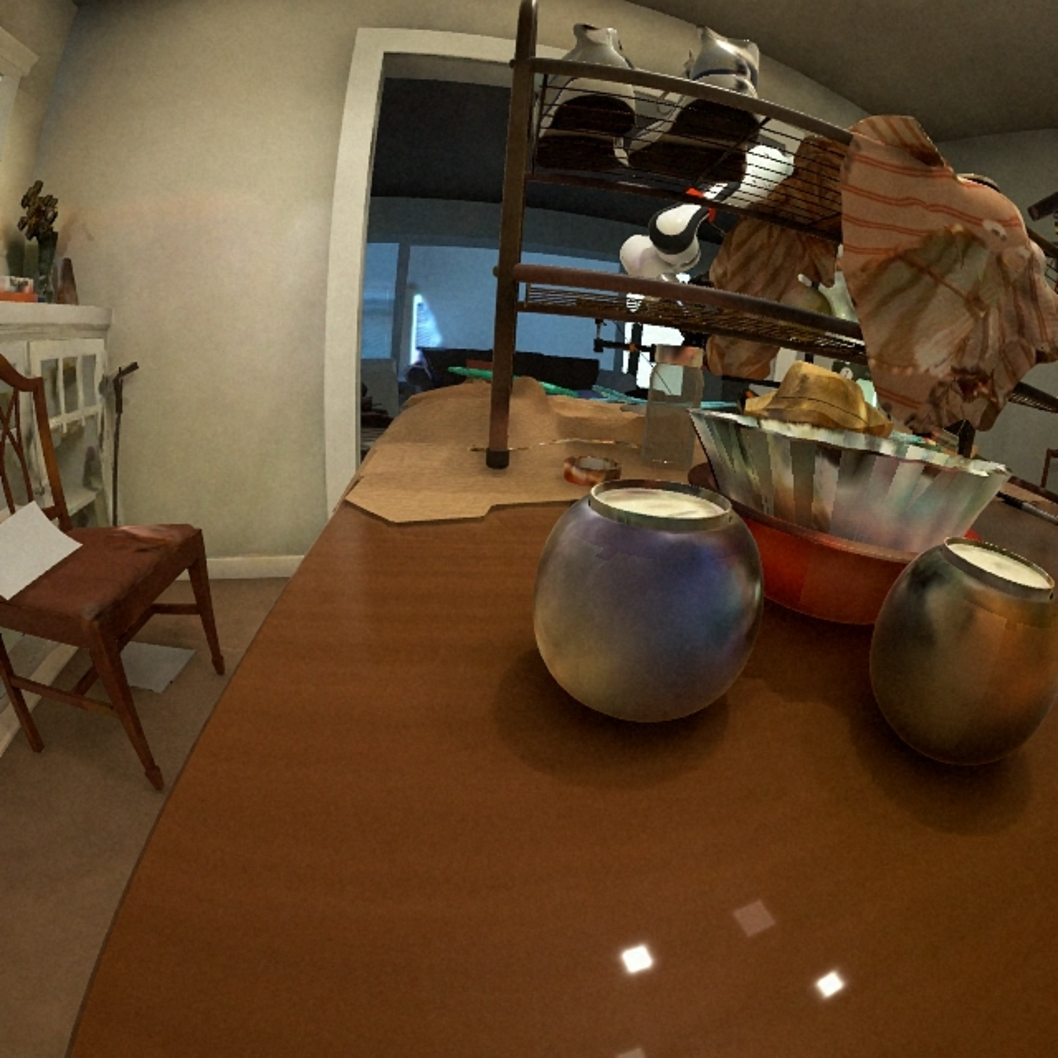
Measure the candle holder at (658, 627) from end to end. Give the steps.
Physical span ≈ 5.9 cm
Endpoints: (532, 599), (760, 623)
Span in pixels = √((760 - 532)² + (623 - 599)²) = 229 px
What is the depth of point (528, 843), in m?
0.095
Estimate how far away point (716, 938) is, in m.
0.072
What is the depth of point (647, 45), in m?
1.512
